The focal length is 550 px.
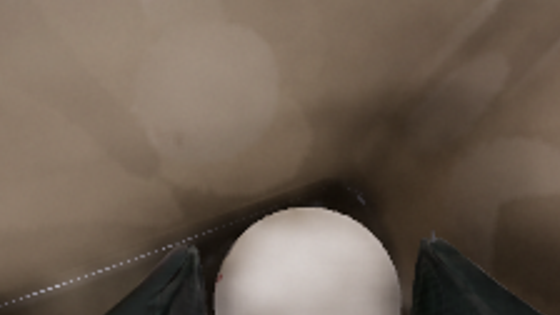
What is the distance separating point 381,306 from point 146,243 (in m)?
0.060

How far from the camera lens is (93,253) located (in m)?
0.126

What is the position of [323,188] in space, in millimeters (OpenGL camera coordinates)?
(12, -9, -150)

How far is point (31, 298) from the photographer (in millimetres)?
126

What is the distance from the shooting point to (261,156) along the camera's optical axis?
12.1cm

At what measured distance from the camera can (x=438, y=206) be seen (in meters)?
0.131

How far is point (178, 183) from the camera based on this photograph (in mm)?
115

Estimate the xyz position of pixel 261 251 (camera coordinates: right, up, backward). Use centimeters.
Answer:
(-0.3, -1.8, -10.7)

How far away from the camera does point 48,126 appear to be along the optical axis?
0.269 ft

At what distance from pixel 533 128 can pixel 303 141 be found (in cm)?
4.7

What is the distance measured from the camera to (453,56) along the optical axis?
4.37 inches

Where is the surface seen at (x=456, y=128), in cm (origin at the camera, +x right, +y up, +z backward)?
(3.9, 0.6, -12.2)

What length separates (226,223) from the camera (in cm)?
14.1

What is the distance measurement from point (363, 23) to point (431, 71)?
27 millimetres

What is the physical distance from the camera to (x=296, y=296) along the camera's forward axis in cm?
10.0
